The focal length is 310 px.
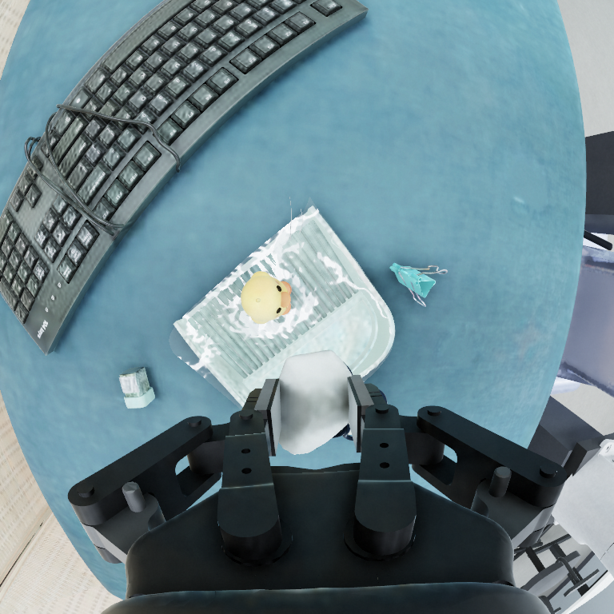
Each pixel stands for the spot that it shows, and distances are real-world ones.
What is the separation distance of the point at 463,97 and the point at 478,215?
0.113m

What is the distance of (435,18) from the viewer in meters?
0.191

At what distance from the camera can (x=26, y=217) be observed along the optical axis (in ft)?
0.667

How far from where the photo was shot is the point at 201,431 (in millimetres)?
95

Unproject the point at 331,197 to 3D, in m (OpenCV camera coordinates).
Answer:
(0.019, -0.085, 0.233)

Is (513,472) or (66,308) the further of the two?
(66,308)

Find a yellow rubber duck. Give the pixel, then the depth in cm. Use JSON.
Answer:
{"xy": [257, 294], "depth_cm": 19.9}

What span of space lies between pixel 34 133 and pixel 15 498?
0.869 metres

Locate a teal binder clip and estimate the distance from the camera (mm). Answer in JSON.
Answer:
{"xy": [408, 277], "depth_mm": 219}

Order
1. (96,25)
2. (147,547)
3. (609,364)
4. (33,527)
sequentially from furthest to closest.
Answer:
(33,527)
(609,364)
(96,25)
(147,547)

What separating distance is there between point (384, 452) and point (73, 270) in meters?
0.272

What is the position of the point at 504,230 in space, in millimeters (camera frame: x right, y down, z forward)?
(183, -71, 243)

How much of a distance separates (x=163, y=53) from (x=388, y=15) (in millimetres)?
203

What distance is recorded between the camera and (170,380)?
0.263 meters

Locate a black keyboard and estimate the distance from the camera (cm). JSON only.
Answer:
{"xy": [43, 238], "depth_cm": 20.6}

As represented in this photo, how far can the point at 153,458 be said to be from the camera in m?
0.078

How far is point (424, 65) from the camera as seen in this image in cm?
20.5

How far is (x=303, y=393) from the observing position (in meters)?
0.138

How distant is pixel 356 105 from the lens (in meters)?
0.215

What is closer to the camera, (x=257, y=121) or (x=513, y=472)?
(x=513, y=472)
